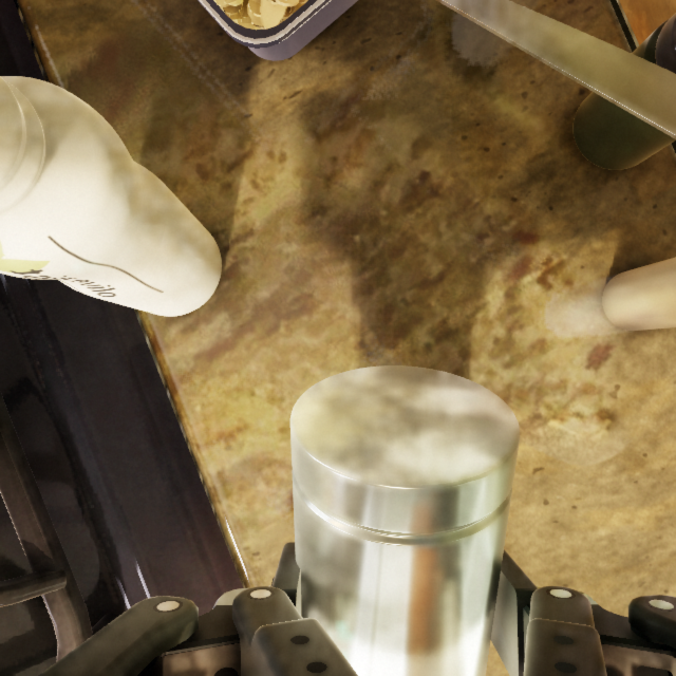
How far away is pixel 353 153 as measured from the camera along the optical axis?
0.306m

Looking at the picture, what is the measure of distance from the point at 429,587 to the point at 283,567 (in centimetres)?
3.9

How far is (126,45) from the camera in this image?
0.307 metres

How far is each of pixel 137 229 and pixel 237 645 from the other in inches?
4.71

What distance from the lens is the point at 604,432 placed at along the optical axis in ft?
0.992

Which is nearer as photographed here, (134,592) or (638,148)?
(638,148)

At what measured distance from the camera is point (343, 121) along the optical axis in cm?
30.7

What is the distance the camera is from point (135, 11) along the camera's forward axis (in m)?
0.308

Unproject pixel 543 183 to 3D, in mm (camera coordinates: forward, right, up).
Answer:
(307, 108, 81)

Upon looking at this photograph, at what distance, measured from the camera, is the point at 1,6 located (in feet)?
0.989

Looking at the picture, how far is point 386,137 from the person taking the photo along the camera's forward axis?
307mm

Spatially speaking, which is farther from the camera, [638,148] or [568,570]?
[568,570]

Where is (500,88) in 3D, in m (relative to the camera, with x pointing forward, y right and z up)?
(0.309, 0.086, 0.132)

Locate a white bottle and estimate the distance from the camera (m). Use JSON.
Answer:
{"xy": [109, 252], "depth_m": 0.166}

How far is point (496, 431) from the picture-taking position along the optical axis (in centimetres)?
13.2

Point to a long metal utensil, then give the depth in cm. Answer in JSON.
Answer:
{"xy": [631, 74], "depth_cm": 20.2}

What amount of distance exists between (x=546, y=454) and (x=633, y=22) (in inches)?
9.04

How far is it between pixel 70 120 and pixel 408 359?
200mm

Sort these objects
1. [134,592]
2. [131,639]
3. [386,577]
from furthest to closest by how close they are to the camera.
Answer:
[134,592] → [386,577] → [131,639]
